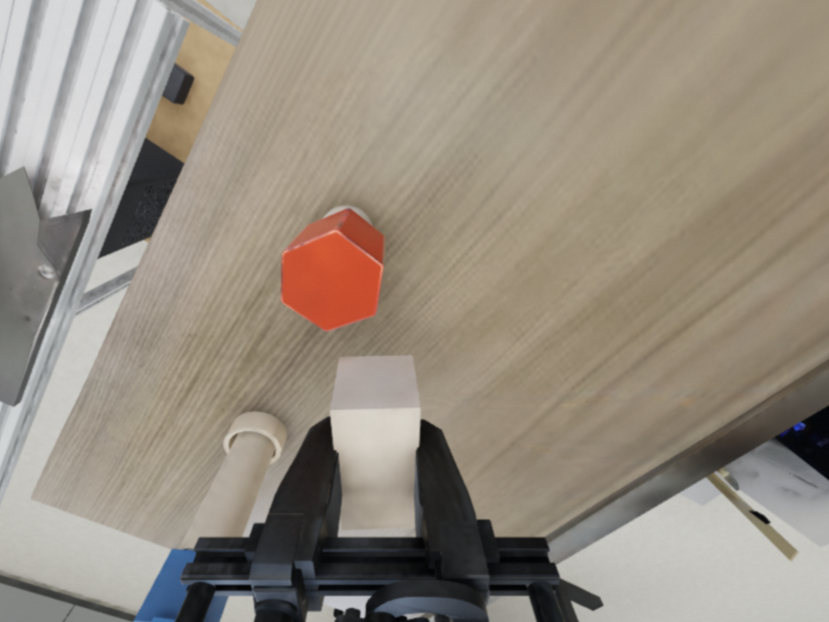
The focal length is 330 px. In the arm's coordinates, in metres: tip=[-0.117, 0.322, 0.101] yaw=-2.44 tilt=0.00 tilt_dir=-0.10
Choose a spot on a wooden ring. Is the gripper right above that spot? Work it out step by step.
Wooden ring: at (262, 422)
Going straight down, the gripper lands at: (383, 317)
Error right in the image ≈ -0.090 m
Error up in the image ≈ -0.085 m
Image right, in the arm's axes = (cos(yaw), sin(yaw)) = (cos(-2.44), sin(-2.44)) = (-0.764, -0.645)
Image up, in the arm's axes = (-sin(yaw), cos(yaw)) = (0.645, -0.764)
Move = error right × image right + error up × image up = -0.090 × (-0.764, -0.645) + (-0.085) × (0.645, -0.764) = (0.014, 0.123) m
Target = tip + move = (-0.117, 0.322) + (0.014, 0.123) = (-0.103, 0.445) m
Distance to move = √(0.014² + 0.123²) = 0.124 m
Lined up (within 0.02 m)? 0.124 ≥ 0.02, so no
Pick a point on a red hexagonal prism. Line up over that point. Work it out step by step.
Red hexagonal prism: at (319, 284)
Going straight down, the gripper lands at: (383, 317)
Error right in the image ≈ -0.023 m
Error up in the image ≈ 0.056 m
Image right, in the arm's axes = (cos(yaw), sin(yaw)) = (cos(-2.44), sin(-2.44)) = (-0.764, -0.645)
Image up, in the arm's axes = (-sin(yaw), cos(yaw)) = (0.645, -0.764)
Move = error right × image right + error up × image up = -0.023 × (-0.764, -0.645) + 0.056 × (0.645, -0.764) = (0.054, -0.028) m
Target = tip + move = (-0.117, 0.322) + (0.054, -0.028) = (-0.063, 0.294) m
Distance to move = √(0.054² + (-0.028)²) = 0.061 m
Lined up to begin with (within 0.02 m)? 0.061 ≥ 0.02, so no
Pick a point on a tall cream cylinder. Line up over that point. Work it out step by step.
Tall cream cylinder: at (242, 493)
Going straight down, the gripper lands at: (383, 317)
Error right in the image ≈ -0.087 m
Error up in the image ≈ -0.093 m
Image right, in the arm's axes = (cos(yaw), sin(yaw)) = (cos(-2.44), sin(-2.44)) = (-0.764, -0.645)
Image up, in the arm's axes = (-sin(yaw), cos(yaw)) = (0.645, -0.764)
Move = error right × image right + error up × image up = -0.087 × (-0.764, -0.645) + (-0.093) × (0.645, -0.764) = (0.006, 0.127) m
Target = tip + move = (-0.117, 0.322) + (0.006, 0.127) = (-0.111, 0.449) m
Distance to move = √(0.006² + 0.127²) = 0.127 m
Lined up to begin with (within 0.02 m)? 0.127 ≥ 0.02, so no
